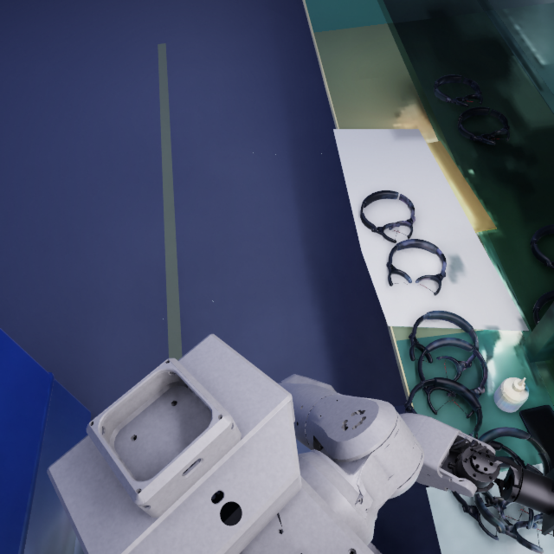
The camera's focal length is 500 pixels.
camera proximity the black curved frames at 472,399 vs the point at 112,492 ... the point at 112,492
the point at 112,492–the black curved frames at 472,399 distance ... 0.85 m
larger camera distance the cardboard at 454,180 or the point at 248,265 ... the point at 248,265
